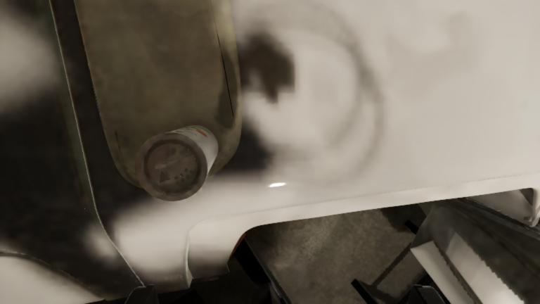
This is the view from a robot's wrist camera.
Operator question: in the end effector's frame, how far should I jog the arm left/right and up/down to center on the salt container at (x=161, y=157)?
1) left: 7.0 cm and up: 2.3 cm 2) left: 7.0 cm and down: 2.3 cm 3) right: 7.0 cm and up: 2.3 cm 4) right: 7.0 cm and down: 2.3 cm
1
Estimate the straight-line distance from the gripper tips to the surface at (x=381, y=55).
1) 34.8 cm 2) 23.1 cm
2
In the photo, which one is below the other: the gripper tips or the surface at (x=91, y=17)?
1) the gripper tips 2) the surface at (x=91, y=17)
1
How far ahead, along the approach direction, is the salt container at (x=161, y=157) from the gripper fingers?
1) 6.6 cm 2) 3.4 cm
1
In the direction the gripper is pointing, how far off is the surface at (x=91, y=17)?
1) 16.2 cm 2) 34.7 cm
1
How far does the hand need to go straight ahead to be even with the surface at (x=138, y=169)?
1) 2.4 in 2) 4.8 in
1
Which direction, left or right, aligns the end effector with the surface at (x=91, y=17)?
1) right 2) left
2
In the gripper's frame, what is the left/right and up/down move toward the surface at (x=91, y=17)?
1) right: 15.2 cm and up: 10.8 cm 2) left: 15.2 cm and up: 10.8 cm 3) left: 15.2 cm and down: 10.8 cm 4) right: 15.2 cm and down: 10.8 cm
2
